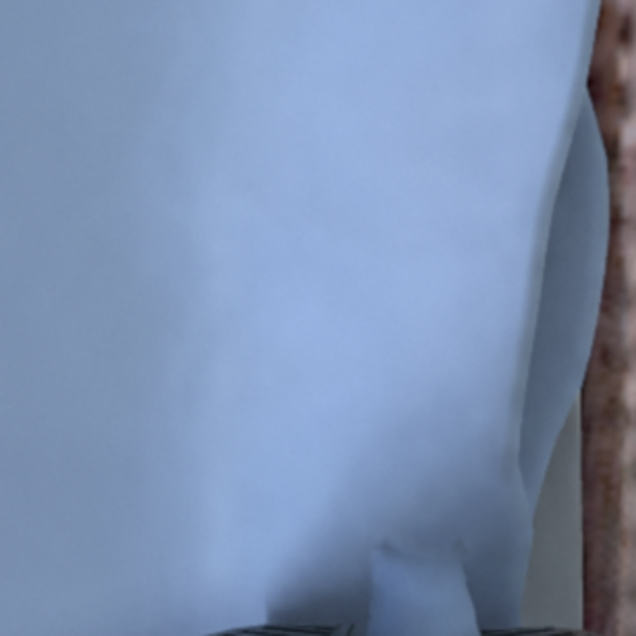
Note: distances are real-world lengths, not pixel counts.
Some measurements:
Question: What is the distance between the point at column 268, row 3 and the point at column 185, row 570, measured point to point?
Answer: approx. 5.7 centimetres

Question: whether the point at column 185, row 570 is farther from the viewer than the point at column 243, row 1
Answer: yes

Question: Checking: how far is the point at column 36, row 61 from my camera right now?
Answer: approx. 11.0 centimetres

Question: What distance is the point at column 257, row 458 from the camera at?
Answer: approx. 12.6 centimetres

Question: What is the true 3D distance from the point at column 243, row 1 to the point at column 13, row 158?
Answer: approx. 2.4 centimetres

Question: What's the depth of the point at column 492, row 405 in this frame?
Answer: approx. 11.8 centimetres

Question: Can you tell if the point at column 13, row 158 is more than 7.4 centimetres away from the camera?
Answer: yes

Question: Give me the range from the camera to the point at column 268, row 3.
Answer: approx. 11.1 centimetres

